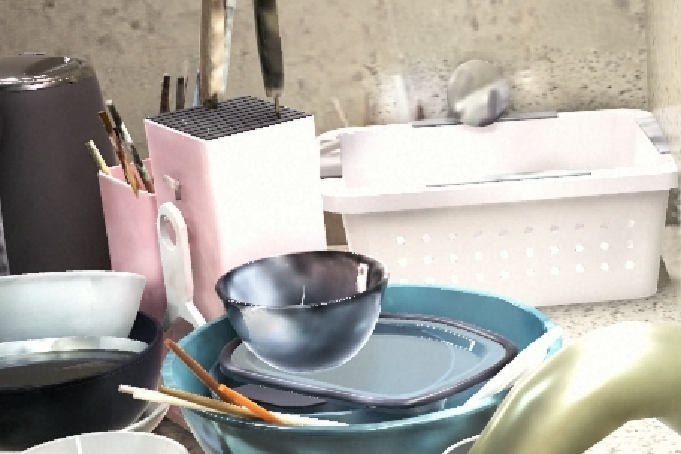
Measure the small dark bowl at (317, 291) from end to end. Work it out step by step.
Real size ≈ 10.1 cm
Opposite edges: (225, 311), (380, 311)
Apparent size = 380 - 225 = 155 px
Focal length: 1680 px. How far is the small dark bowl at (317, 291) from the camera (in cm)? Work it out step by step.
Distance = focal length · real size / apparent size = 1680 · 10.1 / 155 = 109.5 cm
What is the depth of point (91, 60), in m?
1.595
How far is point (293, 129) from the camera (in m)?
1.194
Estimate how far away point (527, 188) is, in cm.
141.1
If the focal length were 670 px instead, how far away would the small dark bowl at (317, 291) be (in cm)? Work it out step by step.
Distance = focal length · real size / apparent size = 670 · 10.1 / 155 = 43.7 cm
